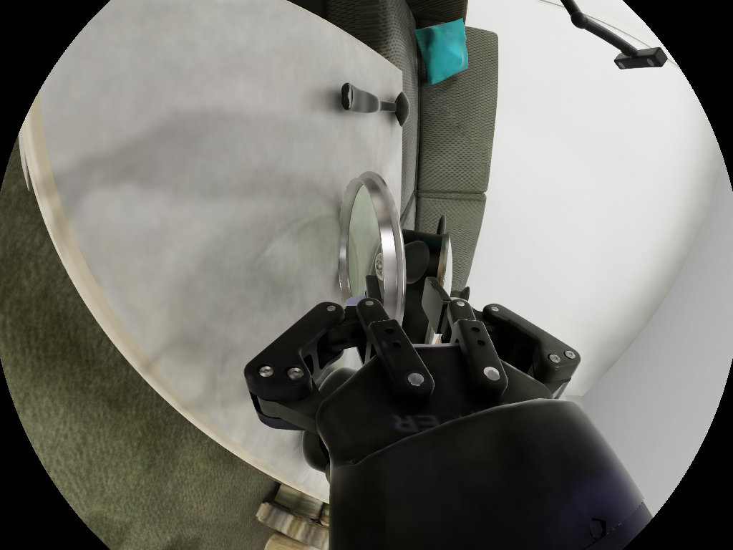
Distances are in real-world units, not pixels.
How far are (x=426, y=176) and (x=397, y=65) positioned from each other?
61.6 cm

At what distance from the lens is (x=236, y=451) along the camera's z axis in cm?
13.7

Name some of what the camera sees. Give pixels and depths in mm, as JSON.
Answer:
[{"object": "big black spoon", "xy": [361, 98], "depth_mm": 214}]

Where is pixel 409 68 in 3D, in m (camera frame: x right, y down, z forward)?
(0.138, -0.667, 0.643)

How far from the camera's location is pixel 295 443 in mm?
229

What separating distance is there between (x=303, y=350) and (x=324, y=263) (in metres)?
0.154

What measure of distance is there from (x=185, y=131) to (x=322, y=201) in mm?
142

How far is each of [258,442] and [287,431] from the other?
0.050 m

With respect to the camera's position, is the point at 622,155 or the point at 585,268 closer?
the point at 622,155

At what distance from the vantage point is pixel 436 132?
963 mm

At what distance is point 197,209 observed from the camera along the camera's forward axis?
0.318 ft

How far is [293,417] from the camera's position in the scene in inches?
2.92

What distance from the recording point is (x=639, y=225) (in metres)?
0.963

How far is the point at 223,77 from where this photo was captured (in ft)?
0.279

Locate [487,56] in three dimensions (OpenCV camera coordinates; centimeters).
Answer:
(51.2, -92.0, 73.3)

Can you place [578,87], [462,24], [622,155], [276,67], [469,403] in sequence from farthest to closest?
[622,155]
[578,87]
[462,24]
[276,67]
[469,403]

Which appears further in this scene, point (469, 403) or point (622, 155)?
point (622, 155)

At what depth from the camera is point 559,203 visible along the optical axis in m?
1.150
